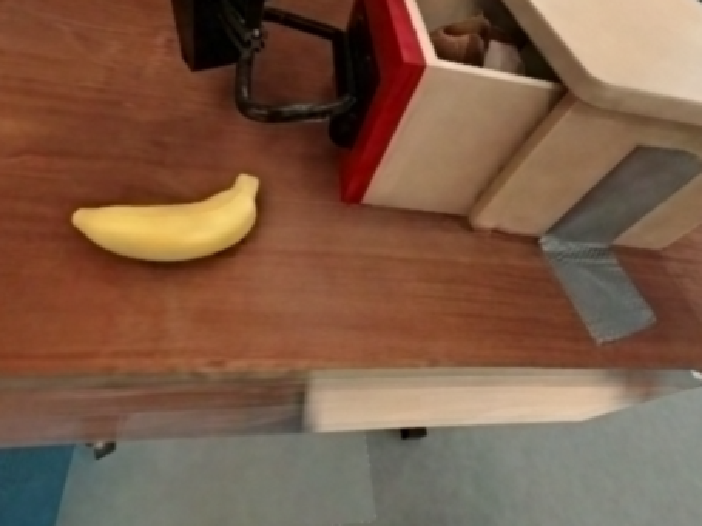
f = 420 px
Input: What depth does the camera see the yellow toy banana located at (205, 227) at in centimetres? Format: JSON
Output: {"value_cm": 16.3}
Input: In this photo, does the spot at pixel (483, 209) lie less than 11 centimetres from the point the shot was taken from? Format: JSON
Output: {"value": false}
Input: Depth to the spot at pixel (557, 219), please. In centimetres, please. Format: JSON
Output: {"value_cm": 23.1}
